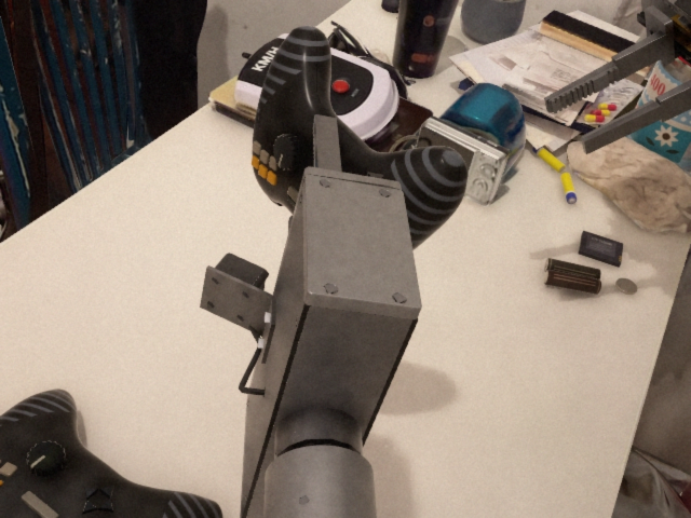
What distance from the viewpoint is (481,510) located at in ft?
1.749

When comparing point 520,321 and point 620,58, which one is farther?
point 520,321

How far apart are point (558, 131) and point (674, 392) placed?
690 millimetres

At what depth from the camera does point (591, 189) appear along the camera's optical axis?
84.4 cm

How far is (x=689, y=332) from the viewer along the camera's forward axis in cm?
129.2

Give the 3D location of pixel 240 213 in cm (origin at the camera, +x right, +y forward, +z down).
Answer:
(-9.6, 72.7, -4.2)

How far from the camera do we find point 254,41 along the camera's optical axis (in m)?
1.354

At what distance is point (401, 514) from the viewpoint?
0.521 m

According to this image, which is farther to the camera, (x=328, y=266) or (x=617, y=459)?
(x=617, y=459)

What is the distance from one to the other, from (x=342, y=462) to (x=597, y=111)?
678mm

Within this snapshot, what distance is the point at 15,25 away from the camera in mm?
841

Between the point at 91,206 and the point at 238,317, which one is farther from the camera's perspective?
the point at 91,206

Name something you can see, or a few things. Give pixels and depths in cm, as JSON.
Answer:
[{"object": "board eraser", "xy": [611, 43], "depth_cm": 93.6}, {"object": "receipt", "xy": [549, 44], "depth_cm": 94.5}]

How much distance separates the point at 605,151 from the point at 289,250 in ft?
1.947

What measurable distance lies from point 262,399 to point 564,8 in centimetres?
90.4

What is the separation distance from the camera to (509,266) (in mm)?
732

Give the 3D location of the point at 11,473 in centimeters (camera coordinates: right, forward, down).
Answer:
(-18.7, 44.5, 12.0)

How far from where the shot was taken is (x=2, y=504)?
1.425ft
